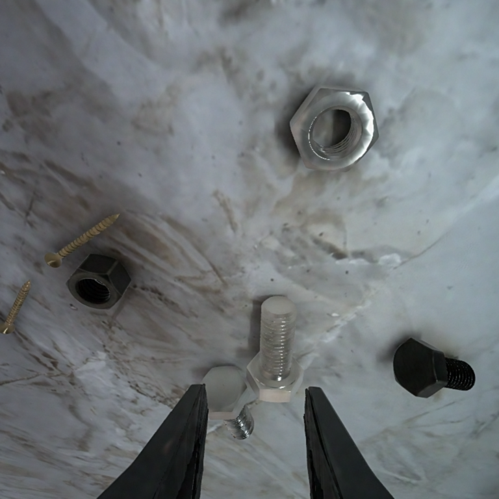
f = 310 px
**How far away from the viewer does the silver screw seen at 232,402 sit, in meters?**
0.151 m

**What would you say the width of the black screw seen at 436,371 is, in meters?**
0.022 m

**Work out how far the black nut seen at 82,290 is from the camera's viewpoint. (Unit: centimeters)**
13.0 cm

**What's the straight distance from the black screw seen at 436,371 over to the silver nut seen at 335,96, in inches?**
4.6 in

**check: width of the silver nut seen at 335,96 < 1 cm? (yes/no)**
No

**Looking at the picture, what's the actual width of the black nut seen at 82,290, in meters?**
0.021 m

